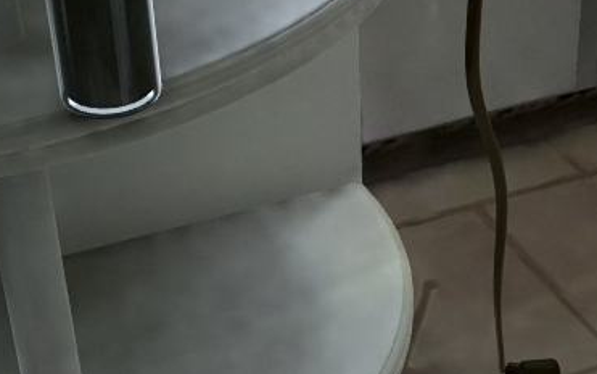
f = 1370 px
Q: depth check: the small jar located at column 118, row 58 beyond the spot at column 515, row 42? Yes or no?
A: No
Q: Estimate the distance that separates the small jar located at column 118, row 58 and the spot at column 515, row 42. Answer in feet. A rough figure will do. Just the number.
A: 4
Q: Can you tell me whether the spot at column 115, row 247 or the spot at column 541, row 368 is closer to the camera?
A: spot at column 115, row 247
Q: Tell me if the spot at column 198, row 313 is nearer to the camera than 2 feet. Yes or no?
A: No
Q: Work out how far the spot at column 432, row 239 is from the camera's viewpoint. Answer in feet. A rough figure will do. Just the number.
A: 5
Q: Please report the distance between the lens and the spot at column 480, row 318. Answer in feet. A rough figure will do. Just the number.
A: 5
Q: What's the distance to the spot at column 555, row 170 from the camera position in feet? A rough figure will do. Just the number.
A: 5
